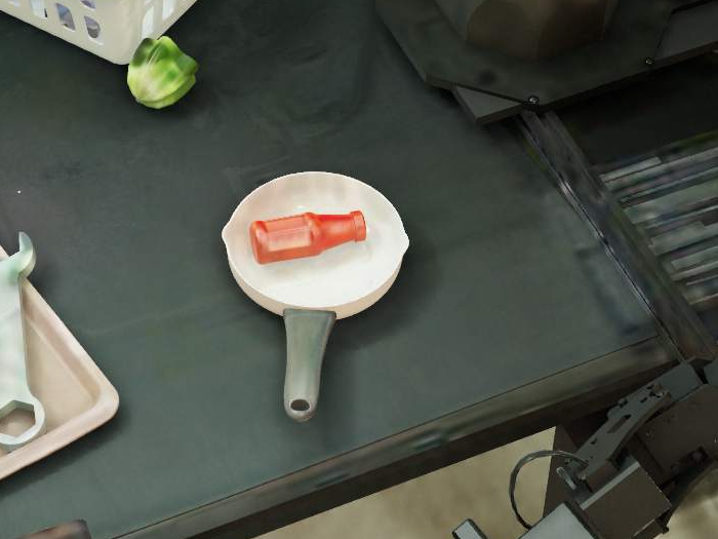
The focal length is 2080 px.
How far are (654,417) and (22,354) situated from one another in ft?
1.571

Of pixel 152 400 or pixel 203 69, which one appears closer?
pixel 152 400

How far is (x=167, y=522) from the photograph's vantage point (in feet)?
4.085

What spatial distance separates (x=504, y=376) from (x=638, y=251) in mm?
132

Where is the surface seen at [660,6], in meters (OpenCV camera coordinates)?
(0.217, -0.190, 1.504)

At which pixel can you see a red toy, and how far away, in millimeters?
[291, 245], 1355 millimeters

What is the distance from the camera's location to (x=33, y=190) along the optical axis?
1418 mm

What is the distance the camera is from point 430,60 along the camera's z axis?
146.7 cm

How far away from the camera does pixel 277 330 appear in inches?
52.82

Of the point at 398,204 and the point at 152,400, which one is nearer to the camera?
the point at 152,400

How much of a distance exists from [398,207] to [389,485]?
0.212 m

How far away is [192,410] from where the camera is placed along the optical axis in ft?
4.261

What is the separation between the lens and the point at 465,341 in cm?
133.8

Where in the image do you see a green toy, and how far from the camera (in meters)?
(174, 70), 1.451 meters

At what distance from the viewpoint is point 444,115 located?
147.1cm

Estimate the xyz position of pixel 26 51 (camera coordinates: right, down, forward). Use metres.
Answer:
(-0.241, -0.157, 1.507)

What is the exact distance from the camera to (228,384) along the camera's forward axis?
1.312 metres

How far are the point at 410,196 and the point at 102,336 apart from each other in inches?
9.28
